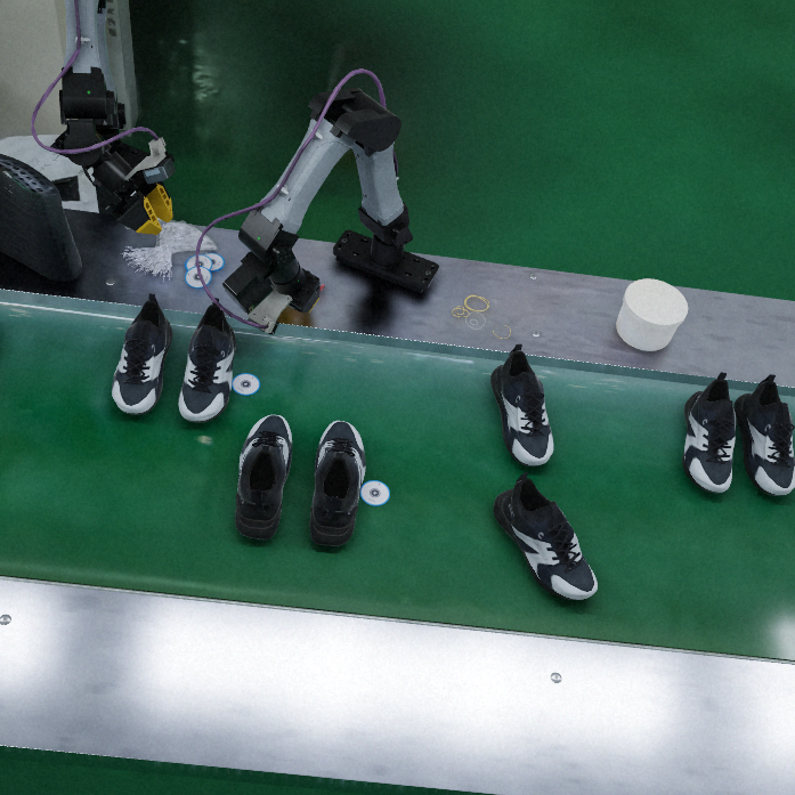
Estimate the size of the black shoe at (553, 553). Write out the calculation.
Real size ≈ 20.0 cm
Edge pixels: (511, 489), (583, 598)
Apparent size = sqrt((583 - 511)^2 + (598 - 489)^2) = 131 px
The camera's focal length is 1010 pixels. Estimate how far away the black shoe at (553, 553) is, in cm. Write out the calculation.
Depth = focal length * real size / apparent size = 1010 * 20.0 / 131 = 154.2 cm
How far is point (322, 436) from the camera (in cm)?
168.3
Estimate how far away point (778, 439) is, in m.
1.738
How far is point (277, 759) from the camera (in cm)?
135.1
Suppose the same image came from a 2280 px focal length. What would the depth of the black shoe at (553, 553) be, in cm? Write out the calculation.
Depth = focal length * real size / apparent size = 2280 * 20.0 / 131 = 348.1 cm
